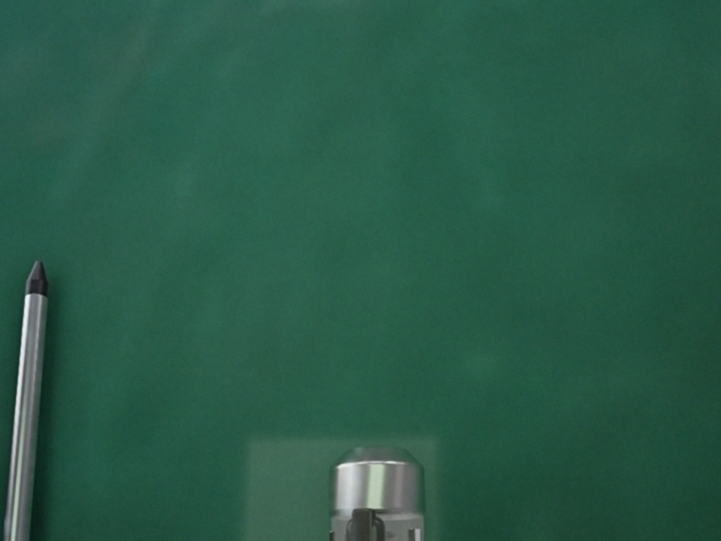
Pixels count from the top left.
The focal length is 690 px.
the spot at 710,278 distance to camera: 17.2cm.
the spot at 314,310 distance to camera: 17.1cm.
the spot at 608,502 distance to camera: 15.0cm.
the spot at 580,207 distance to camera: 18.1cm.
